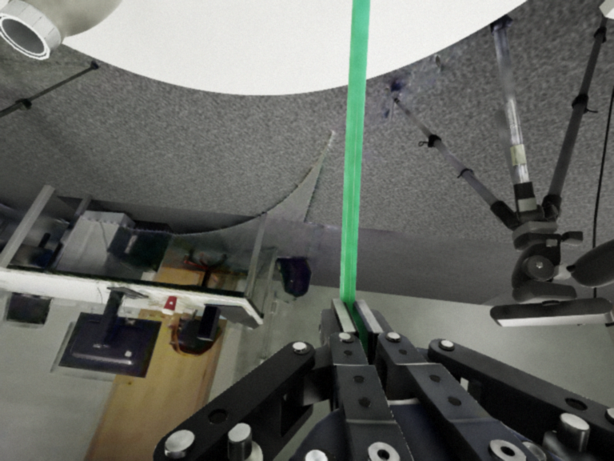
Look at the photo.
viewer distance to pixel 401,126 (millimeters): 1514
lens-to-green stick at 357,8 distance (millimeters): 132
sensor-to-pixel 269,170 distance (millimeters): 1949
viewer distance to pixel 461,394 (millimeters): 82
pixel 388,60 distance from lens (millimeters): 483
pixel 292,124 camera range (millimeters): 1588
straight-line distance pixel 161,77 to pixel 269,170 (millimeters): 1390
pixel 424,89 depth from viewpoint (millimeters): 1319
